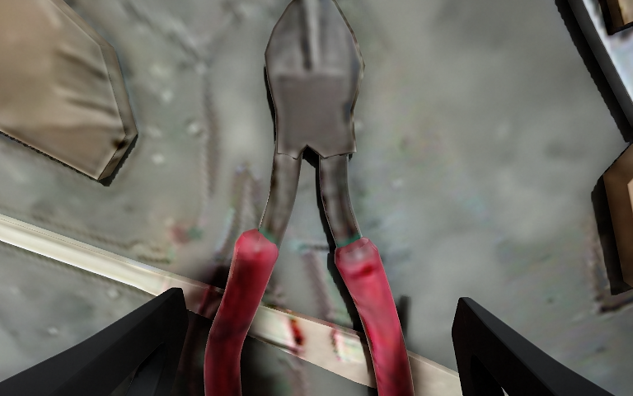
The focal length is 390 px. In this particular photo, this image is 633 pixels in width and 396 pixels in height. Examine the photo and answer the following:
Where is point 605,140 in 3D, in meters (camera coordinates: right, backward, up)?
(0.097, -0.131, 0.019)

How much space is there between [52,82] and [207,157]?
0.05 m

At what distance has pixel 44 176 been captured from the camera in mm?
142

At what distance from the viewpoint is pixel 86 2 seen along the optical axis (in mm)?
125

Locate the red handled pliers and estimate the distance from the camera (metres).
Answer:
[321,34], 0.116 metres

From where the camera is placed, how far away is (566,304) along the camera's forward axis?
0.15 m

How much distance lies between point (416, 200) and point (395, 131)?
0.085 feet

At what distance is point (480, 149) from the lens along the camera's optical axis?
133 millimetres

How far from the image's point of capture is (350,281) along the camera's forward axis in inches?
5.10

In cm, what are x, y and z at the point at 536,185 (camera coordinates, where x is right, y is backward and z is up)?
(7.6, -13.6, 0.4)

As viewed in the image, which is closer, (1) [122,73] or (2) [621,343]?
(1) [122,73]

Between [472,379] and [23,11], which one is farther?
[23,11]

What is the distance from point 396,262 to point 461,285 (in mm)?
27

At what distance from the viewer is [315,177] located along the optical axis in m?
0.14

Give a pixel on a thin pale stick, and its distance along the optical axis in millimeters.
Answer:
(194,294), 149 millimeters

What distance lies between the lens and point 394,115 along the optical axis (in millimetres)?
131

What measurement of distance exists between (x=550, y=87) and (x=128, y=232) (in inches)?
6.14

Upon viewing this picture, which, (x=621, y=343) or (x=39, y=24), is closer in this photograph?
(x=39, y=24)

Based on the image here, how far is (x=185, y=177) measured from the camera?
0.14 meters
